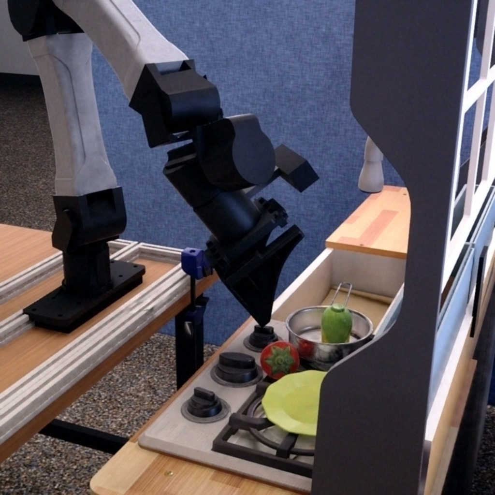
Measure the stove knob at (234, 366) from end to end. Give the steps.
Actual span ≈ 4.6 cm
Edges: (216, 365), (258, 369)
Span in the image = √((258 − 216)² + (369 − 365)²) = 42 px
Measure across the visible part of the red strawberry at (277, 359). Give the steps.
Actual span ≈ 4.1 cm
Edges: (261, 367), (297, 351)
Span in the image = √((297 − 261)² + (367 − 351)²) = 39 px
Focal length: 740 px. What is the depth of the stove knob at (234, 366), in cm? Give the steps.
Distance = focal length × actual span ÷ span in the image = 740 × 4.6 ÷ 42 = 81.0 cm
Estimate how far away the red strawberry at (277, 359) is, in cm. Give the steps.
Distance = focal length × actual span ÷ span in the image = 740 × 4.1 ÷ 39 = 77.8 cm
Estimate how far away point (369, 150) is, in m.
1.027
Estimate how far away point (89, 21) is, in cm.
82.0
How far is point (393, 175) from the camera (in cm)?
161.6
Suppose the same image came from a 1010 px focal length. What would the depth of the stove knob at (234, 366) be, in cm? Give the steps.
Distance = focal length × actual span ÷ span in the image = 1010 × 4.6 ÷ 42 = 110.6 cm
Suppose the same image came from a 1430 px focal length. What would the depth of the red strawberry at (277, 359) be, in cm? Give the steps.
Distance = focal length × actual span ÷ span in the image = 1430 × 4.1 ÷ 39 = 150.3 cm
